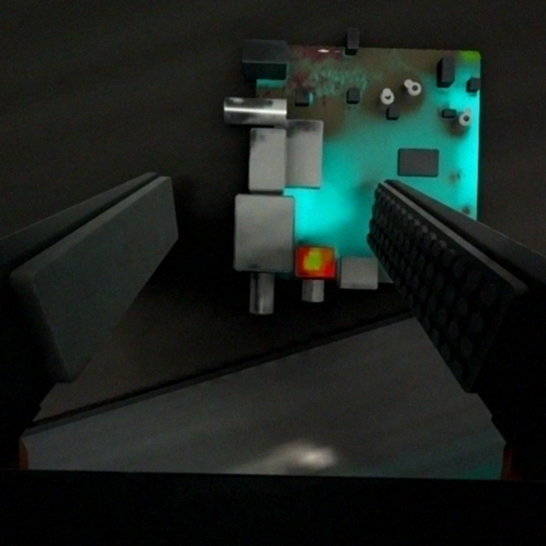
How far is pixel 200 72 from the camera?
12.8 centimetres

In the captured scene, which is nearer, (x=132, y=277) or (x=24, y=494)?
(x=24, y=494)

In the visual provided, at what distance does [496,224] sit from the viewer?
0.127m

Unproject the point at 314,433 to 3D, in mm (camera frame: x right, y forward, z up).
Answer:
(16, 120, -61)

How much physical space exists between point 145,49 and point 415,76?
0.357ft

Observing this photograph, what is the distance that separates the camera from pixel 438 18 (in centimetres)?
12.8

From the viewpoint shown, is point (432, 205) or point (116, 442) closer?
point (432, 205)

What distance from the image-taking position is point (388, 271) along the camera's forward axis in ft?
0.273

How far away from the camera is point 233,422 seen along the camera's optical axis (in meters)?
0.119

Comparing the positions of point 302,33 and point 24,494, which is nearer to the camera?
point 24,494

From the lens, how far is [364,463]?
12.0 centimetres

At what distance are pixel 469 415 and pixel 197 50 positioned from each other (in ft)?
0.587

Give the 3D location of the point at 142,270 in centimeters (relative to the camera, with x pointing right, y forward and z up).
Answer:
(-3.2, 7.7, 0.1)

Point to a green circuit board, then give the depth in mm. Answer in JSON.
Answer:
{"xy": [330, 94], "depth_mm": 125}

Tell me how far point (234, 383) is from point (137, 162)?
0.313 ft

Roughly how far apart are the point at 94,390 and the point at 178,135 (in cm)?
10.8

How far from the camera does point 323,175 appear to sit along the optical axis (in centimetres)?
12.4

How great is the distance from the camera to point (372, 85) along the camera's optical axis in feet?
0.409
